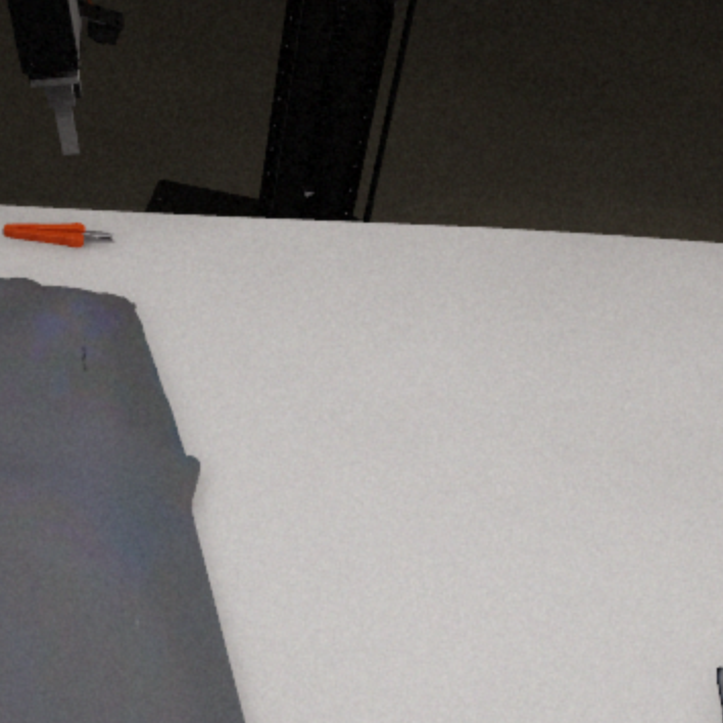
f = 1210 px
the orange handled thread snips @ (x=64, y=237) depth value:
1101 millimetres
extra depth of the spot at (x=348, y=156) over the spot at (x=58, y=605):
1016 millimetres
distance from camera to the spot at (x=319, y=137):
1683 millimetres
the spot at (x=82, y=534) distance from viewpoint:
753 millimetres
